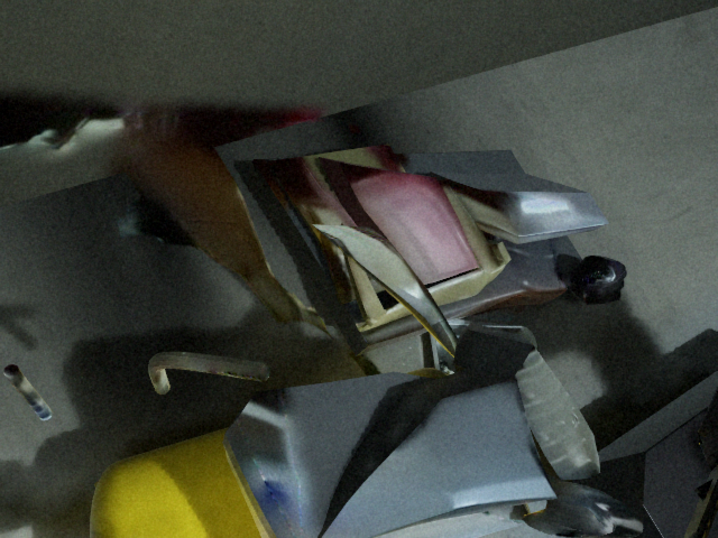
Estimate the camera's range to the surface at (x=672, y=410). Answer in centimeters. Roughly is fine.
Answer:
130
Roughly how far is the surface at (x=675, y=493) from the surface at (x=647, y=451) in the actual scene, in centimeters? Roughly is fine.
Answer:
8
Can you tell if the surface at (x=688, y=397) is closer to the camera than the surface at (x=129, y=510)? Reply YES or NO.
Answer:
NO
Taking 50 cm as the threshold, is the surface at (x=700, y=461) beyond it from the camera? Reply YES or NO.
Answer:
YES
Give the range difference of the surface at (x=647, y=451) relative to the surface at (x=472, y=348). Answer in centimeters. Roughly is fine.
Answer:
36
